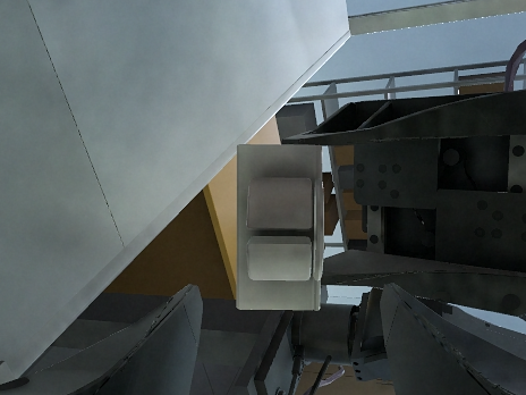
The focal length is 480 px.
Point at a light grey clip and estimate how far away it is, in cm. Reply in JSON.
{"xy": [268, 259], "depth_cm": 16.2}
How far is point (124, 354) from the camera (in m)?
0.09
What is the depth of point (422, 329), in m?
0.11
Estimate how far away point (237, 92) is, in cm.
43.2
